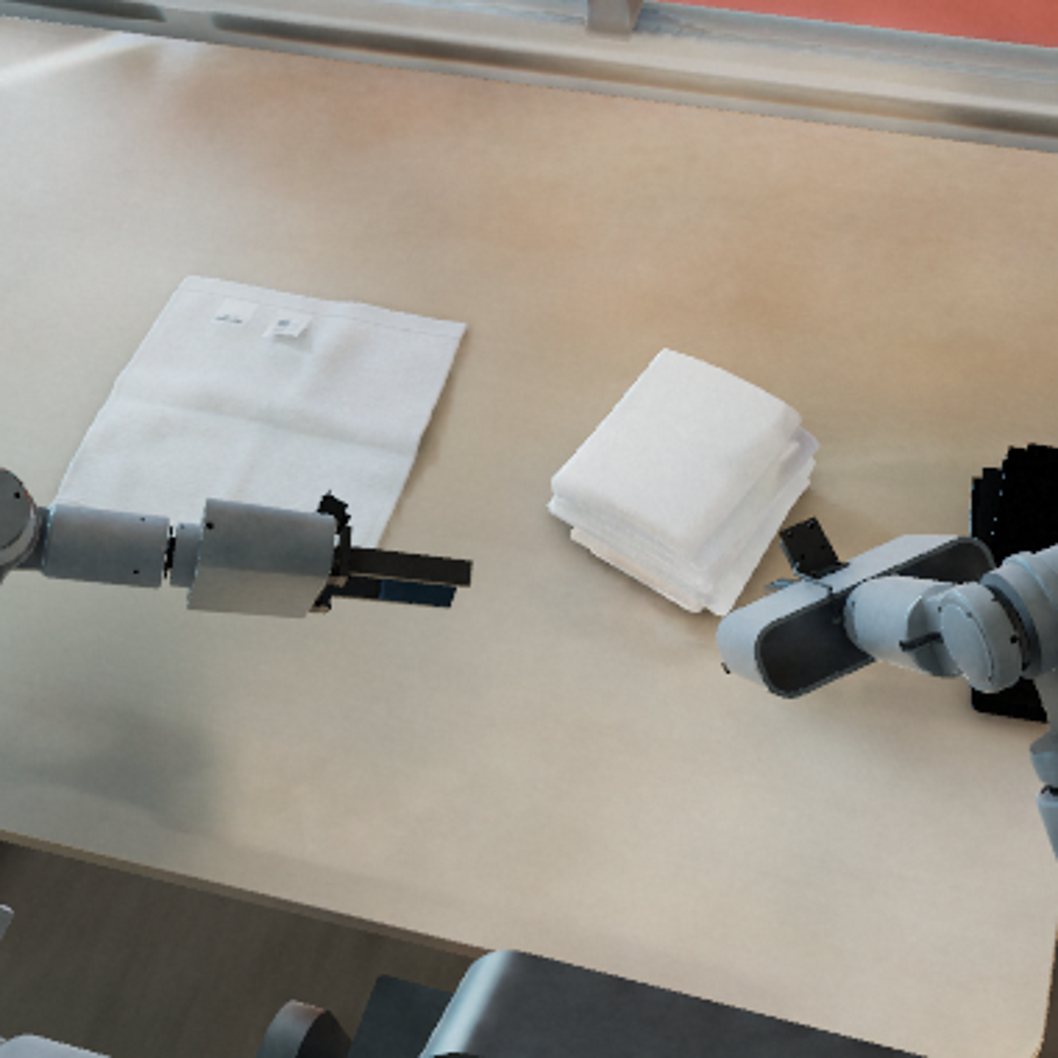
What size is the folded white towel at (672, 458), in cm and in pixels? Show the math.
Real span: about 15.3 cm
Endpoints: (623, 517), (740, 378)
Apparent span = sqrt((740 - 623)^2 + (517 - 378)^2) = 182 px
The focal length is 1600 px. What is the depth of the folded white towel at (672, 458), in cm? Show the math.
Depth = focal length * real span / apparent span = 1600 * 15.3 / 182 = 134.5 cm
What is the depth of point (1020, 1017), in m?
1.118
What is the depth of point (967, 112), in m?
1.638
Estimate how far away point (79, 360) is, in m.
1.526
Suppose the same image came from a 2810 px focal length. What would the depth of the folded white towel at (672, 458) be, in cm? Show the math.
Depth = focal length * real span / apparent span = 2810 * 15.3 / 182 = 236.2 cm
